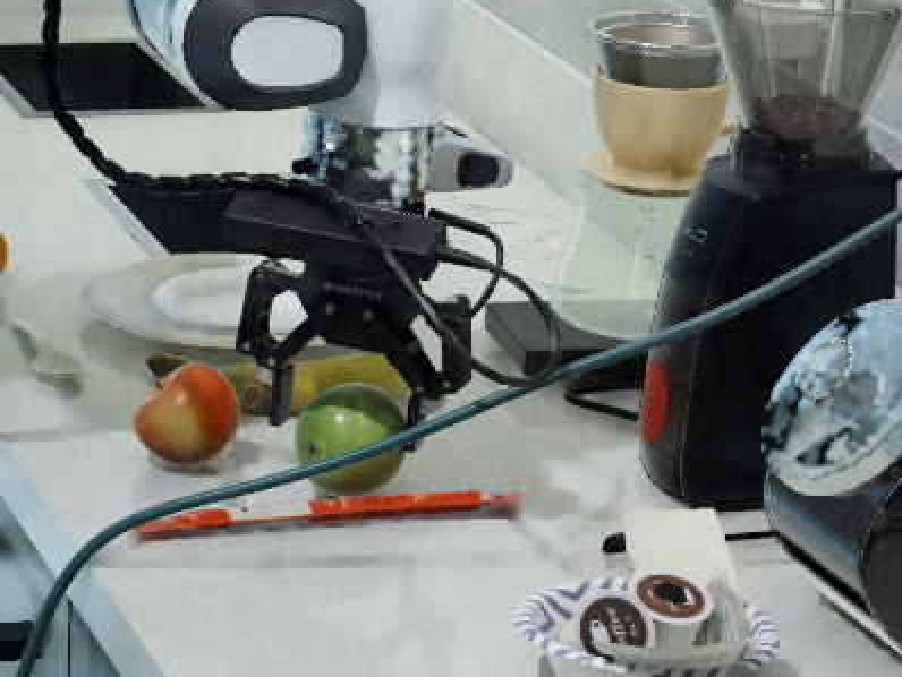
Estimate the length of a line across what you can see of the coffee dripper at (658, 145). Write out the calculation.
Real size: about 7.4 cm
Opposite edges: (655, 192), (663, 88)
Size in the image = sqrt((663 - 655)^2 + (192 - 88)^2) = 104 px
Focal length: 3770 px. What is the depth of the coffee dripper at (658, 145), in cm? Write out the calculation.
Distance = focal length * real size / size in the image = 3770 * 7.4 / 104 = 268.2 cm
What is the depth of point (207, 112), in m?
3.319
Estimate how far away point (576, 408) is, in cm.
262.6
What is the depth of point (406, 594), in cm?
226.8
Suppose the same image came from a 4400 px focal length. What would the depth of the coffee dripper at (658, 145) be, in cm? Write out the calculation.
Distance = focal length * real size / size in the image = 4400 * 7.4 / 104 = 313.1 cm
